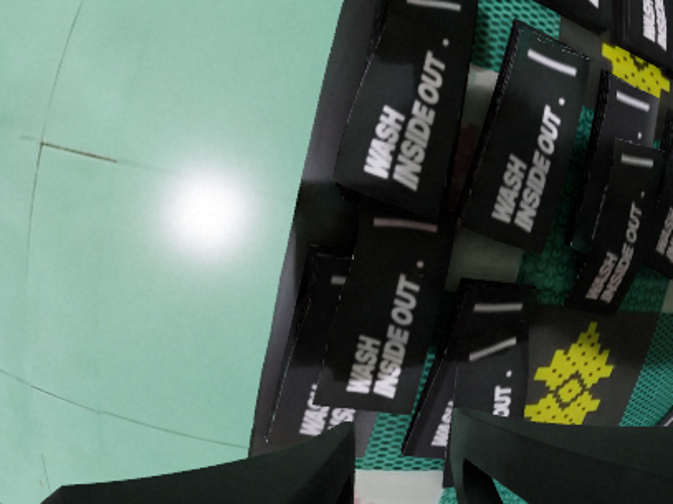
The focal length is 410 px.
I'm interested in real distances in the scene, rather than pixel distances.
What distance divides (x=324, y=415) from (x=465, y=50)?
6.21 inches

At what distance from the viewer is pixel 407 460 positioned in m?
0.181

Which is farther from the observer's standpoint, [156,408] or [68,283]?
[156,408]

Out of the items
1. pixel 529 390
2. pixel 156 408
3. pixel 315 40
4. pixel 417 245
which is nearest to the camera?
pixel 417 245

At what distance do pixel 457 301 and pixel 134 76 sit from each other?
1.253ft

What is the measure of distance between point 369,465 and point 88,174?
38.4 cm

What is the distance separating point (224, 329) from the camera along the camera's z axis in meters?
0.420

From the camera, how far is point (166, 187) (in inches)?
15.21

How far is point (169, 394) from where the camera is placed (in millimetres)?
428

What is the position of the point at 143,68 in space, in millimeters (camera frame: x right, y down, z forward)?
(-206, -181, 360)

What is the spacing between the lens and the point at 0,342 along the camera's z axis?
1.300ft

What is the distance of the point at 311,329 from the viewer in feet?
0.504

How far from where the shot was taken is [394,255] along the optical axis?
0.501 ft

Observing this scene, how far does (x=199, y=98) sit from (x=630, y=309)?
402 millimetres

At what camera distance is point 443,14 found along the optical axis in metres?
0.134

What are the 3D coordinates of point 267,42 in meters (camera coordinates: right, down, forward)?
(-0.074, -0.208, 0.369)

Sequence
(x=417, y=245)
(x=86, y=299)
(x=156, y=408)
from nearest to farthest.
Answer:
(x=417, y=245) → (x=86, y=299) → (x=156, y=408)

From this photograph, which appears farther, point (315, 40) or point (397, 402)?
point (315, 40)

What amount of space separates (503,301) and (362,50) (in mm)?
118

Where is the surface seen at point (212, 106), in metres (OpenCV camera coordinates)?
(-0.126, -0.141, 0.376)

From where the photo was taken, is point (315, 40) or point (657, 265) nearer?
point (657, 265)

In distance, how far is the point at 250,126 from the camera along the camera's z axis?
0.384 m
